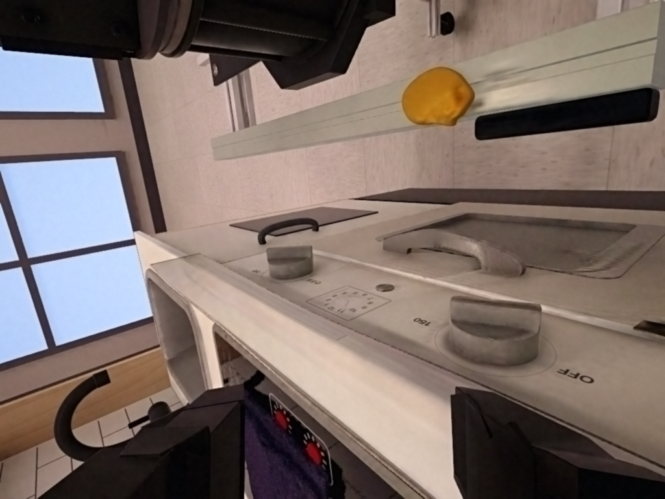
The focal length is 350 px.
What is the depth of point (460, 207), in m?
0.528
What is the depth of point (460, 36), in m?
0.757
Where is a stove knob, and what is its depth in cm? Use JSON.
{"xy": [504, 344], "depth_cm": 14.8}
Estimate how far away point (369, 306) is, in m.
0.223
